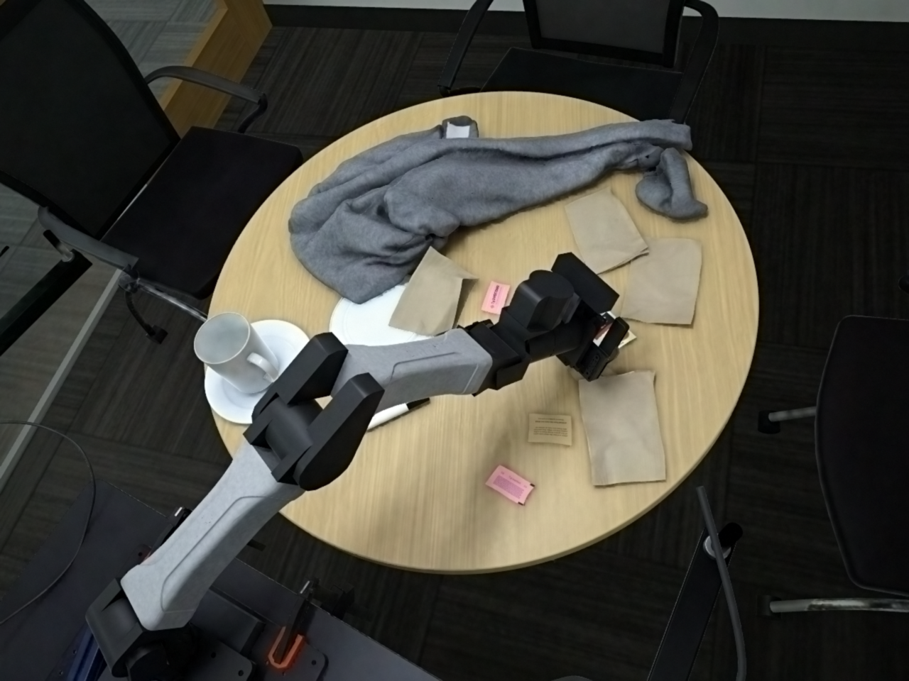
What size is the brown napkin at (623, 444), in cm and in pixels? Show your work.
Physical size ≈ 15.8 cm
Opposite edges: (616, 375), (628, 482)
Apparent size = √((628 - 616)² + (482 - 375)²) = 108 px
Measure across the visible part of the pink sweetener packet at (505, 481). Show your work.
Physical size ≈ 5.8 cm
Opposite edges: (492, 473), (527, 495)
Apparent size = √((527 - 492)² + (495 - 473)²) = 41 px
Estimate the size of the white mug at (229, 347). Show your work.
Physical size ≈ 13.9 cm
Opposite edges: (208, 319), (262, 390)
Apparent size = √((262 - 208)² + (390 - 319)²) = 89 px
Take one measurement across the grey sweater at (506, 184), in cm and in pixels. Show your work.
Physical size ≈ 70.5 cm
Opposite edges: (290, 240), (690, 137)
Apparent size = √((690 - 290)² + (240 - 137)²) = 413 px
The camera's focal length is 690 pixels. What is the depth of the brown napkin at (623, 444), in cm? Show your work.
Distance from the camera = focal length × physical size / apparent size = 690 × 15.8 / 108 = 100.9 cm
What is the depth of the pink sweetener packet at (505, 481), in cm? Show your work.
Distance from the camera = focal length × physical size / apparent size = 690 × 5.8 / 41 = 97.6 cm
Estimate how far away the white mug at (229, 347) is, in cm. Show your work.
Distance from the camera = focal length × physical size / apparent size = 690 × 13.9 / 89 = 107.8 cm
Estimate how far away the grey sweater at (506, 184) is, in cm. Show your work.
Distance from the camera = focal length × physical size / apparent size = 690 × 70.5 / 413 = 117.8 cm
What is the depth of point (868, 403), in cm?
114.9
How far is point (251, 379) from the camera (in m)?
1.060
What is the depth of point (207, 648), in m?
0.769
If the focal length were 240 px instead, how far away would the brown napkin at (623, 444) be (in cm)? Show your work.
Distance from the camera = focal length × physical size / apparent size = 240 × 15.8 / 108 = 35.1 cm
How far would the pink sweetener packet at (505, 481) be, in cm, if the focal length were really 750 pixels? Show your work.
Distance from the camera = focal length × physical size / apparent size = 750 × 5.8 / 41 = 106.1 cm
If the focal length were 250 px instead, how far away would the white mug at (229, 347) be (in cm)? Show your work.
Distance from the camera = focal length × physical size / apparent size = 250 × 13.9 / 89 = 39.0 cm
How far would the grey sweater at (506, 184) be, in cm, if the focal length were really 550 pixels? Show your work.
Distance from the camera = focal length × physical size / apparent size = 550 × 70.5 / 413 = 93.9 cm
